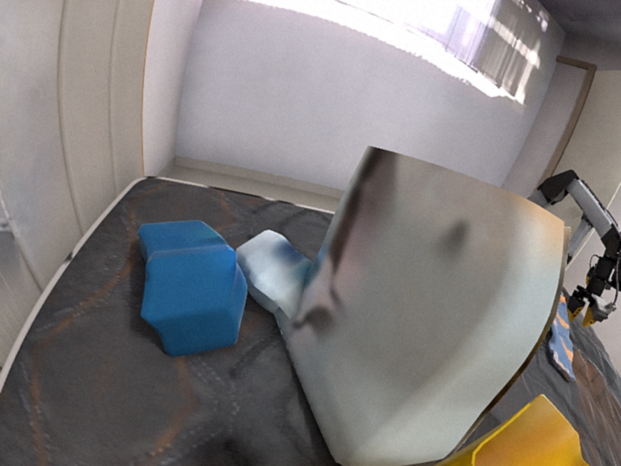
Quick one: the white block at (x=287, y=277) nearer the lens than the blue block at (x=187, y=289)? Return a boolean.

false

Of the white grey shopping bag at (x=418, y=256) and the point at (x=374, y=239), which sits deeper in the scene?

point at (x=374, y=239)

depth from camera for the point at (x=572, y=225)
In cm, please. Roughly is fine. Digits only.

120

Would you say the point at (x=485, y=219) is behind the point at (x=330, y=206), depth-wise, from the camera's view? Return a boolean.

false

